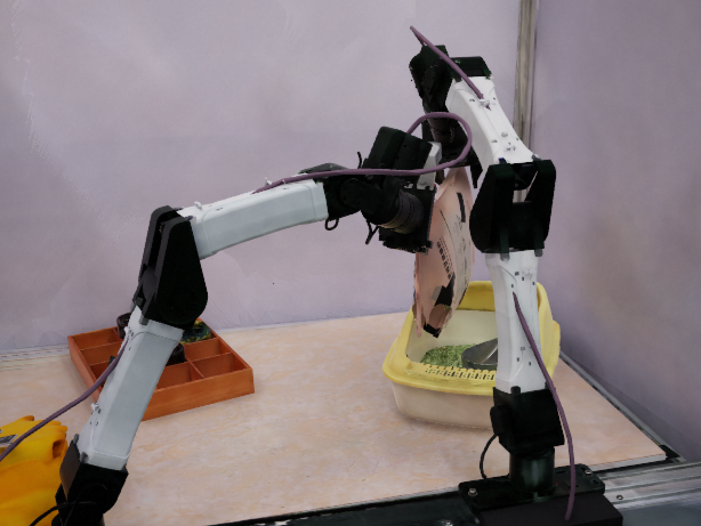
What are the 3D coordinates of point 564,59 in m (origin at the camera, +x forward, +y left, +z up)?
(1.709, -0.431, 0.409)

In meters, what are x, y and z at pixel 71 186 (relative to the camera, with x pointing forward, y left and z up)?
(1.717, 0.564, 0.155)

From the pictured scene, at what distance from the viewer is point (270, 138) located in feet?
5.813

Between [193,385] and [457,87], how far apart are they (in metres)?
0.696

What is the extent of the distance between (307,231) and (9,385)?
0.676 m

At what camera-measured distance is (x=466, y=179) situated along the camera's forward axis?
1.465m

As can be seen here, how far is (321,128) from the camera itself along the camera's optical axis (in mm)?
1788

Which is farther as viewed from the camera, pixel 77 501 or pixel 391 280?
pixel 391 280

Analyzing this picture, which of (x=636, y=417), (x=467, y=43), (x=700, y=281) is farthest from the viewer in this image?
(x=467, y=43)

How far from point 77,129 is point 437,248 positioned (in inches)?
31.45

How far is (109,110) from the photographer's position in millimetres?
1687

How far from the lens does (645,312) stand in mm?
1484

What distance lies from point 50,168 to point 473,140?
0.918 m

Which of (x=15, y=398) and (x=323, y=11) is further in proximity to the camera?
(x=323, y=11)

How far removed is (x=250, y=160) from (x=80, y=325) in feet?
1.663

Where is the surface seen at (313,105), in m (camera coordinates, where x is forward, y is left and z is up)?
(1.770, 0.077, 0.328)

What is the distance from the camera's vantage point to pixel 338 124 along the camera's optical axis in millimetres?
1794

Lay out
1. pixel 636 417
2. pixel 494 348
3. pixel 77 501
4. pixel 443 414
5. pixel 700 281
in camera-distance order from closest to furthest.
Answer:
pixel 77 501 < pixel 700 281 < pixel 443 414 < pixel 636 417 < pixel 494 348

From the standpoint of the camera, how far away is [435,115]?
119.7 centimetres

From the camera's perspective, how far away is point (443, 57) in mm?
1221

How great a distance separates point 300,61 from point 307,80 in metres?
0.042

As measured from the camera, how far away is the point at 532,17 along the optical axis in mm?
1789

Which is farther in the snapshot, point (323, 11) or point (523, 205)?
point (323, 11)
